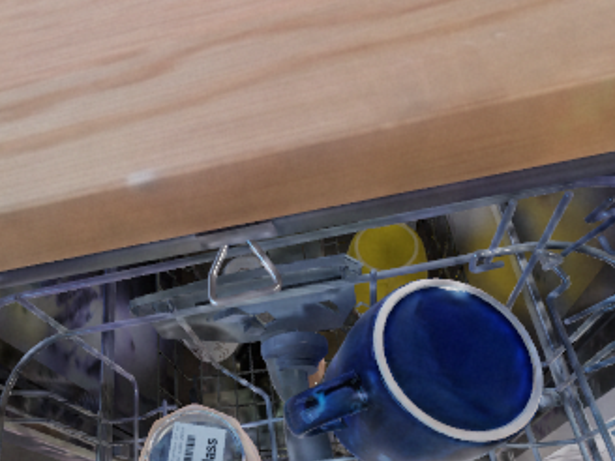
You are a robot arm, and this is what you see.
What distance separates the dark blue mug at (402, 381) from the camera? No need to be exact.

roughly 0.26 m

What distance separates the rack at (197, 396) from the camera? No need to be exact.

roughly 0.71 m

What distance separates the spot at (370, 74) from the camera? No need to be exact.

roughly 0.13 m

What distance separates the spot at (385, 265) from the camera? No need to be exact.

roughly 0.66 m

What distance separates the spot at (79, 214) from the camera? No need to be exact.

roughly 0.13 m

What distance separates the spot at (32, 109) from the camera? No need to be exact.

roughly 0.14 m

